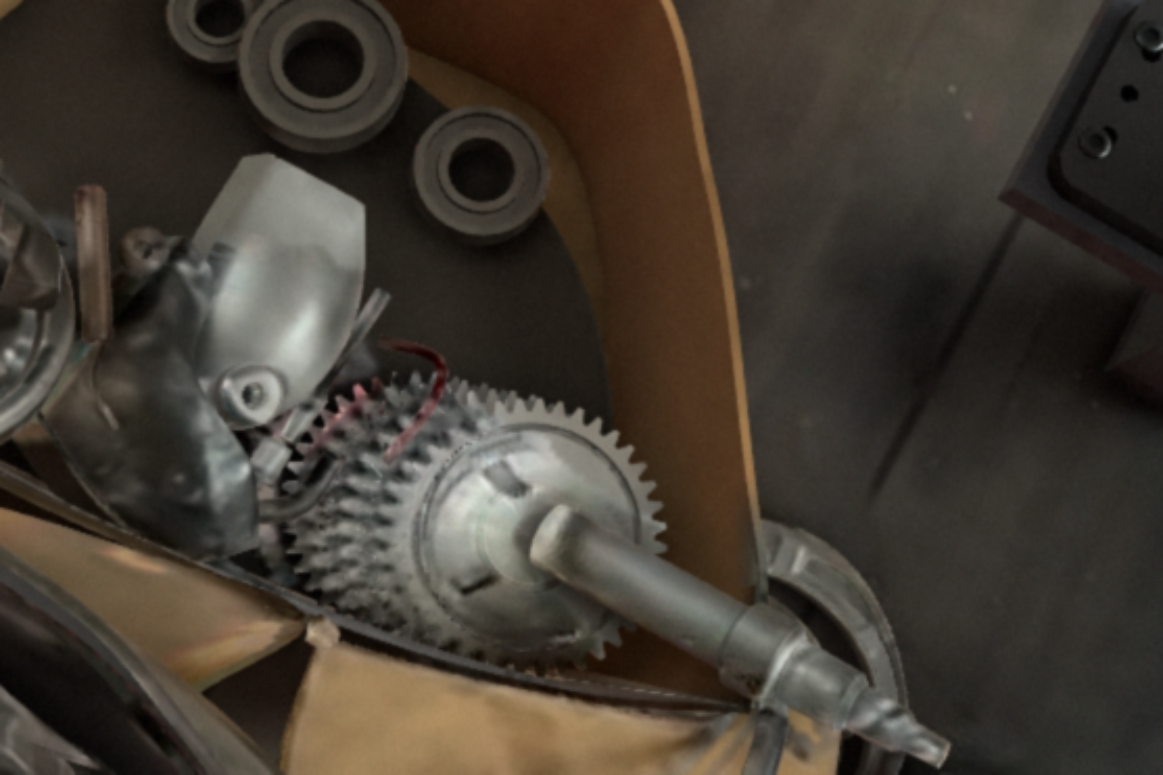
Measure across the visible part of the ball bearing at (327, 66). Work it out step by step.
True size ≈ 5.5 cm
Edge pixels: (236, 66), (407, 66)
Size in the image = 407 - 236 = 171 px
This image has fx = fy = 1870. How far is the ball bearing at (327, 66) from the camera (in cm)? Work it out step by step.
Distance from the camera = focal length × true size / size in the image = 1870 × 5.5 / 171 = 60.1 cm
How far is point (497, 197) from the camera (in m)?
0.623
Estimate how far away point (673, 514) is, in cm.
59.4
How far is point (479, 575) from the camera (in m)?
0.562
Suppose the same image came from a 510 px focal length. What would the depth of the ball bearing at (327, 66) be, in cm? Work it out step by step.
Distance from the camera = focal length × true size / size in the image = 510 × 5.5 / 171 = 16.4 cm
